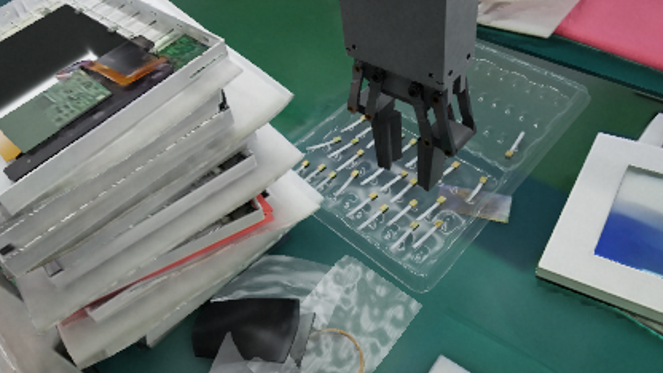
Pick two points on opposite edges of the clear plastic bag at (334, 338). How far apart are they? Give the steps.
Real size ≈ 12.1 cm
Endpoints: (299, 308), (372, 372)
Apparent size = √((372 - 299)² + (372 - 308)²) = 97 px
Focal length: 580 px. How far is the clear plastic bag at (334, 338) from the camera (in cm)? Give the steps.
Depth = focal length · real size / apparent size = 580 · 12.1 / 97 = 72.4 cm
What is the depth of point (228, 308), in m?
0.74
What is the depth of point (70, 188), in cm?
50.6
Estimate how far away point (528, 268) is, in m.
0.73
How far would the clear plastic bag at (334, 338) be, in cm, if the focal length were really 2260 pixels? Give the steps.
Depth = focal length · real size / apparent size = 2260 · 12.1 / 97 = 281.9 cm
